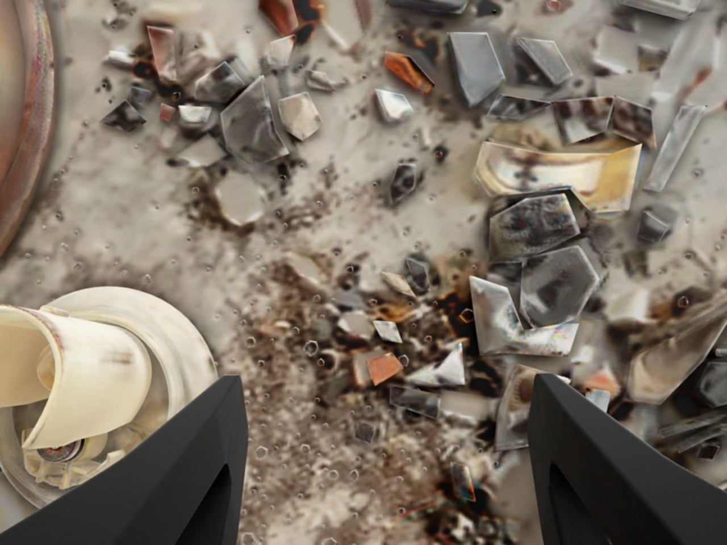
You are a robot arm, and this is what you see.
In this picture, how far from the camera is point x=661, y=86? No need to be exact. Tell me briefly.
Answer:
From where the picture was taken, point x=661, y=86 is about 0.24 meters away.
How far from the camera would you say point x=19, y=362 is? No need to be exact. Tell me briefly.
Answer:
From where the picture was taken, point x=19, y=362 is about 0.19 meters away.
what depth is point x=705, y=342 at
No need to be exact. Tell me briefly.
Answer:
The camera is separated from point x=705, y=342 by 0.22 meters.
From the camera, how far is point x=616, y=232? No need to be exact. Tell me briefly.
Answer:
In camera coordinates, point x=616, y=232 has a depth of 0.23 meters.
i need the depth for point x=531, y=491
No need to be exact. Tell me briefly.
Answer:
The estimated depth of point x=531, y=491 from the camera is 0.22 meters.
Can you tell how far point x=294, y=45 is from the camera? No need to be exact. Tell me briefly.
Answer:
Point x=294, y=45 lies at roughly 0.24 meters from the camera.
